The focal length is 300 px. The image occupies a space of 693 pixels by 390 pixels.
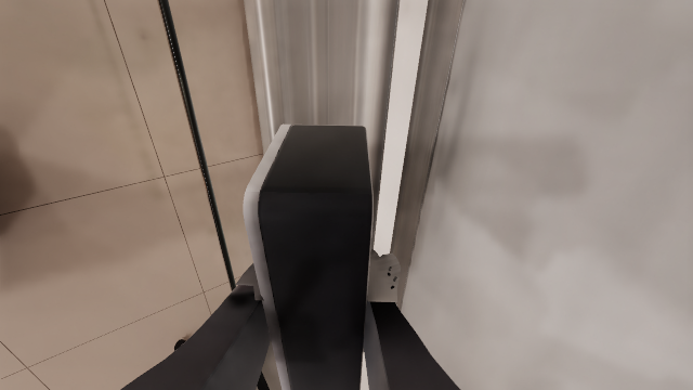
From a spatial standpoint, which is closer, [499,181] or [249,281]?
[249,281]

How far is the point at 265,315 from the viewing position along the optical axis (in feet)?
0.28

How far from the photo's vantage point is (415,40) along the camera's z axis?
1.730ft

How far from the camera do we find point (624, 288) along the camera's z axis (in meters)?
0.10

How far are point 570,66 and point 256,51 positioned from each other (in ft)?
0.36

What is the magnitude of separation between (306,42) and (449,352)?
0.19 m

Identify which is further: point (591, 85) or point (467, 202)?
point (467, 202)

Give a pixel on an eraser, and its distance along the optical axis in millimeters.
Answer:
(304, 291), 79 millimeters

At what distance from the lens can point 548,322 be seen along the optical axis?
0.13m

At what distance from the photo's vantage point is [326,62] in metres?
0.15

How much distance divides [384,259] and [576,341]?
8.8 centimetres

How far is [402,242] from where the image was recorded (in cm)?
19.7

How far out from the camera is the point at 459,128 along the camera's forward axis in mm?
138

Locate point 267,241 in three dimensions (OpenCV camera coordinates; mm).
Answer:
(-18, 11, 69)

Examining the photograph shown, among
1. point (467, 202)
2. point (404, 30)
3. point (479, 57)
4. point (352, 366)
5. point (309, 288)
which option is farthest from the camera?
point (404, 30)

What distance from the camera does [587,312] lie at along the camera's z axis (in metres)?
0.11

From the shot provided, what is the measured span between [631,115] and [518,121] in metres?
0.03

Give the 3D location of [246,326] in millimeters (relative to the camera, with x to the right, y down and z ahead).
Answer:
(-25, 32, 74)
